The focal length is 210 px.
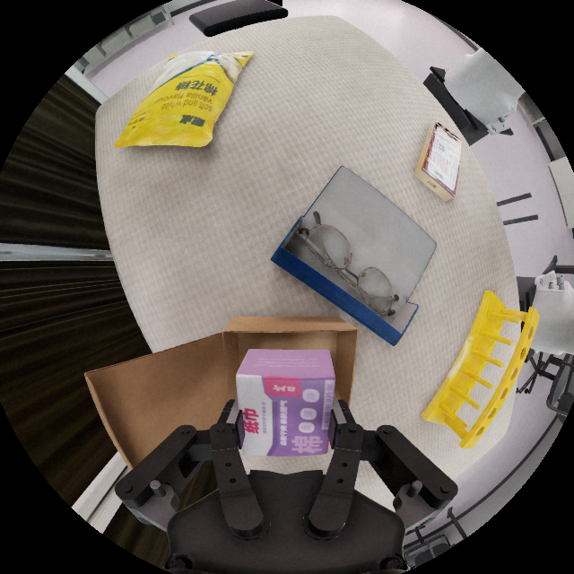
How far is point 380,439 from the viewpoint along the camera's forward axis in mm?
80

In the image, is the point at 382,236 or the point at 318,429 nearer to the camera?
the point at 318,429

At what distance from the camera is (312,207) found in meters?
0.216

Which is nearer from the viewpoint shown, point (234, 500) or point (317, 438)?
point (234, 500)

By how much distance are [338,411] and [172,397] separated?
111mm

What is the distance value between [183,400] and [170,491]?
0.083 m

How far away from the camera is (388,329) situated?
0.195 m

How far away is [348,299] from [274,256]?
7.9cm

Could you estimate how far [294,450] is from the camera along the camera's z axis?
0.115m

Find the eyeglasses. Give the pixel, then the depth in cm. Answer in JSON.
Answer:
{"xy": [333, 250], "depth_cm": 20.2}

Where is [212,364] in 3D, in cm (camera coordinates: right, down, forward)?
(-6.0, 6.3, 15.7)

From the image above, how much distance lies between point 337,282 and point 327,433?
149 millimetres

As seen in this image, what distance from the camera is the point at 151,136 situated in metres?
0.181

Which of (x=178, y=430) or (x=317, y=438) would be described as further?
(x=317, y=438)

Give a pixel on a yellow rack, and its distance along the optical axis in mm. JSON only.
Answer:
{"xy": [439, 413], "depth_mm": 224}

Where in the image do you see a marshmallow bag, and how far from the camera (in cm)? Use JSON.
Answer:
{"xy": [176, 115], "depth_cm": 17.3}

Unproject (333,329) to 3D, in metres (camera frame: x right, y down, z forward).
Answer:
(0.038, 0.035, 0.172)

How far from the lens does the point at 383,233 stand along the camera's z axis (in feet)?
0.714

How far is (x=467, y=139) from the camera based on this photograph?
276 millimetres

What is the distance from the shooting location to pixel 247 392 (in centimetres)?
11.2
